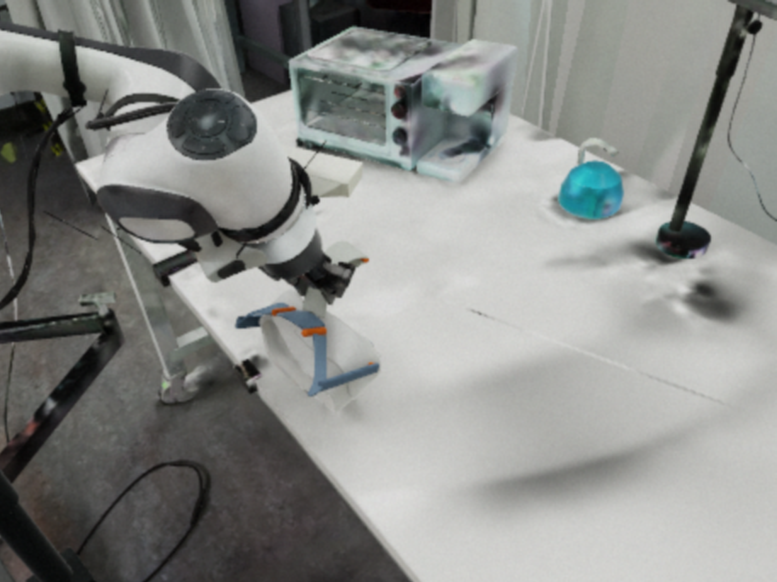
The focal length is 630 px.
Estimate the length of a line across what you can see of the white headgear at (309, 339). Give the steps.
Physical size ≈ 17.2 cm
Endpoints: (272, 304), (363, 390)
Apparent size = √((363 - 272)² + (390 - 304)²) = 125 px
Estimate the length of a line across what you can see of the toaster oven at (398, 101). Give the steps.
Physical size ≈ 47.5 cm
Endpoints: (290, 86), (507, 117)
Apparent size = √((507 - 290)² + (117 - 86)²) = 219 px
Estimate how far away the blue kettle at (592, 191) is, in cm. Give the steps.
Physical size ≈ 13.5 cm
Endpoints: (579, 217), (614, 148)
Apparent size = √((614 - 579)² + (217 - 148)²) = 77 px
Distance = focal length · physical size / apparent size = 630 · 13.5 / 77 = 110.5 cm
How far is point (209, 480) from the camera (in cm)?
173.2
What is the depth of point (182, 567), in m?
1.550
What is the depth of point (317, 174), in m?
0.666
